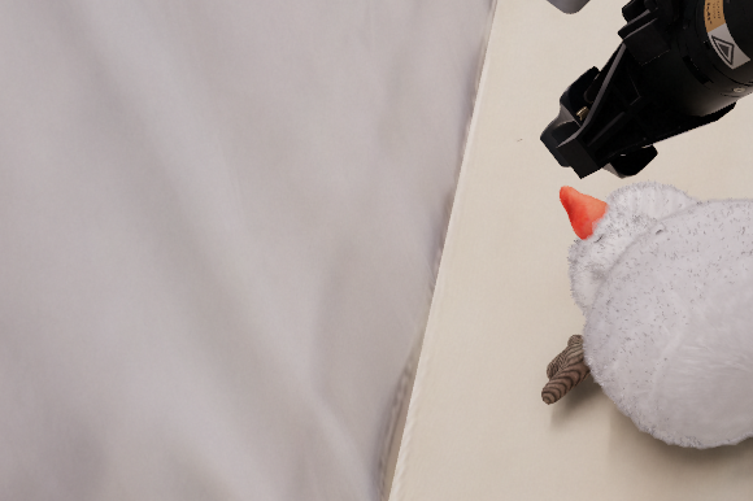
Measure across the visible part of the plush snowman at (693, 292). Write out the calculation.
Physical size ≈ 14.8 cm
Endpoints: (680, 446), (701, 198)
Size in pixels = √((701 − 680)² + (446 − 198)²) = 249 px
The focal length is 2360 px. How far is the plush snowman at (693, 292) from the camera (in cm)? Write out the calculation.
Depth = focal length × physical size / size in pixels = 2360 × 14.8 / 249 = 140.3 cm
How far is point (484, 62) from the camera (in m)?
1.780
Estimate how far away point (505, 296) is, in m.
1.575
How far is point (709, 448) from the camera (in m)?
1.415
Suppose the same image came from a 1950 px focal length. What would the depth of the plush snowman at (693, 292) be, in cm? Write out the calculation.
Depth = focal length × physical size / size in pixels = 1950 × 14.8 / 249 = 115.9 cm
